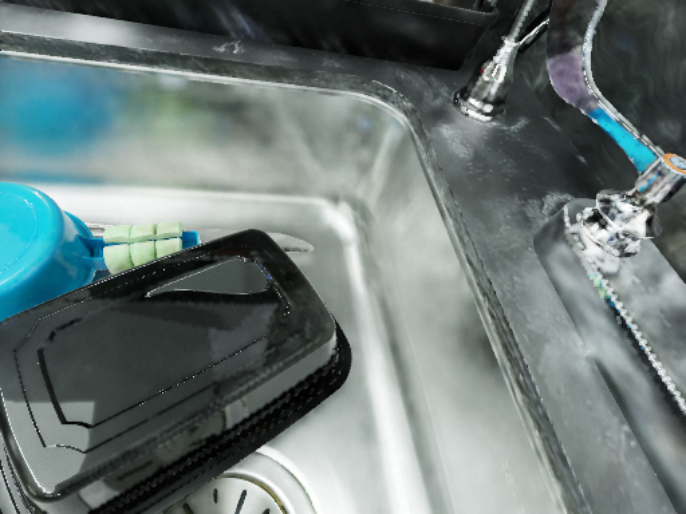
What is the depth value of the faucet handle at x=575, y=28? 7.8 in
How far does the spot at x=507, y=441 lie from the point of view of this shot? 7.5 in
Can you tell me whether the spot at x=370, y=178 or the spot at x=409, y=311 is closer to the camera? The spot at x=409, y=311
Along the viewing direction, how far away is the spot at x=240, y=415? 9.8 in
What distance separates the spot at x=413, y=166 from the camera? 11.8 in
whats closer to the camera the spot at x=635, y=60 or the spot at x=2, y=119 The spot at x=635, y=60
